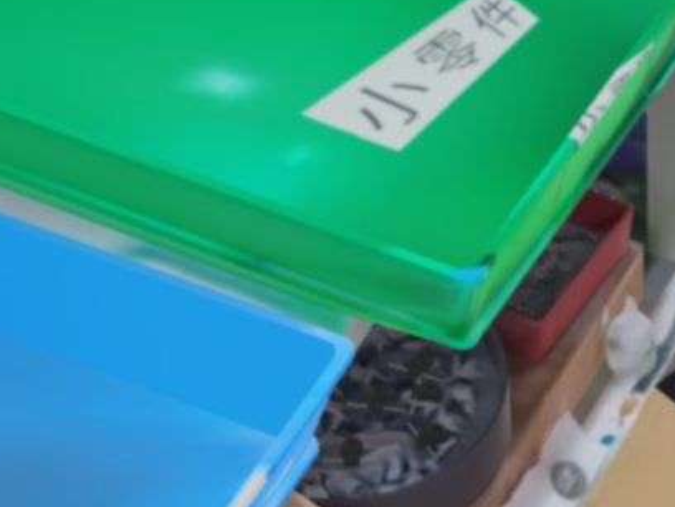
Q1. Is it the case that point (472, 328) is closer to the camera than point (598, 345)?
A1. yes

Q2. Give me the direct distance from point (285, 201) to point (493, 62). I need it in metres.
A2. 0.17

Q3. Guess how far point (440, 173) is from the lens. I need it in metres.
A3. 2.68

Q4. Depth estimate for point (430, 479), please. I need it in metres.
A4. 2.86

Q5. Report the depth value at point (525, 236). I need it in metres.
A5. 2.60

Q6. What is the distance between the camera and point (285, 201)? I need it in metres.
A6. 2.67

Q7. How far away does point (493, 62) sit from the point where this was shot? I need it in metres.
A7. 2.74

